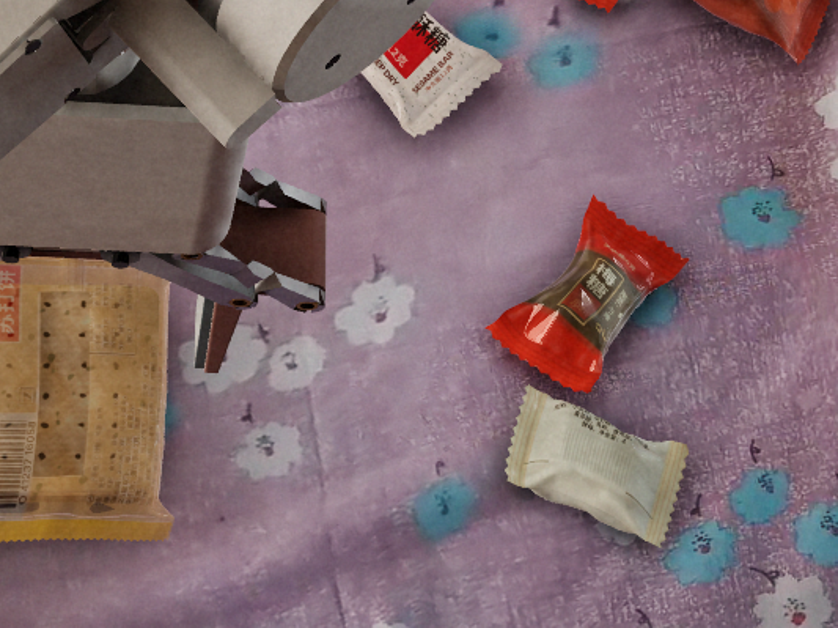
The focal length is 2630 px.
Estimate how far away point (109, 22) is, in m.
0.47
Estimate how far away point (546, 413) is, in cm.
82.4
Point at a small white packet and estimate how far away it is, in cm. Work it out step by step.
Pixel: (587, 454)
Opposite edges: (514, 435), (677, 497)
Apparent size = √((677 - 514)² + (497 - 435)²) = 174 px
Actual size ≈ 5.5 cm
Distance = focal length × actual size / apparent size = 2630 × 5.5 / 174 = 83.1 cm
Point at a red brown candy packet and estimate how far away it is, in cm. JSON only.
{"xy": [543, 326], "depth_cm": 83.2}
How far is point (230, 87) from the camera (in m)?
0.46
